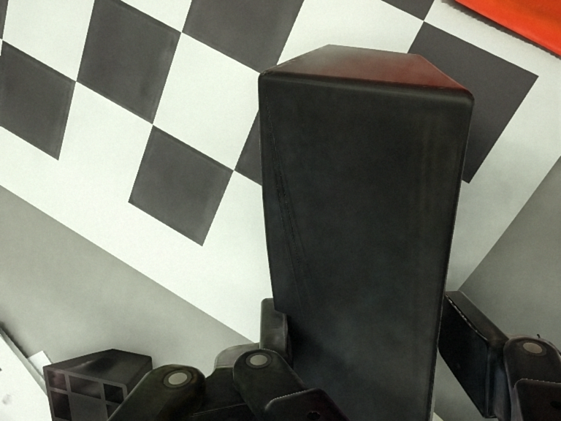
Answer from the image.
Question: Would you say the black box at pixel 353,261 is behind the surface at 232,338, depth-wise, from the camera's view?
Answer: no

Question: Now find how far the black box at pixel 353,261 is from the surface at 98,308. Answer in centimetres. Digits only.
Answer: 18.3

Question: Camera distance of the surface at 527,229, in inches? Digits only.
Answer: 7.0

